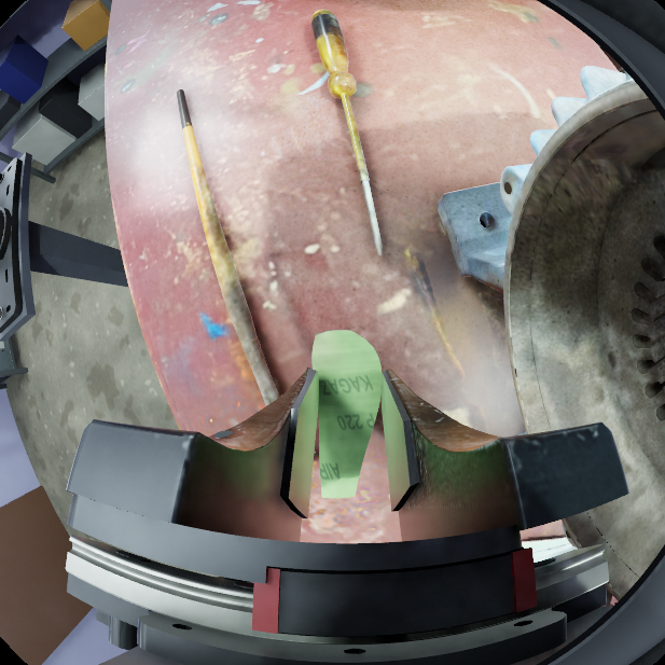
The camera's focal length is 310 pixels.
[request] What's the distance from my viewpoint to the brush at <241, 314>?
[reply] 17.9 centimetres
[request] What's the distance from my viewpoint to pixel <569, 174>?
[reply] 7.5 centimetres
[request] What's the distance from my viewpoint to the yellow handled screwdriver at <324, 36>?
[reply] 16.3 centimetres
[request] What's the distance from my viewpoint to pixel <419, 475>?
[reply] 7.7 centimetres
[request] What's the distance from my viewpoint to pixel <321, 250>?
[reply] 18.9 centimetres
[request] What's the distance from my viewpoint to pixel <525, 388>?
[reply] 13.5 centimetres
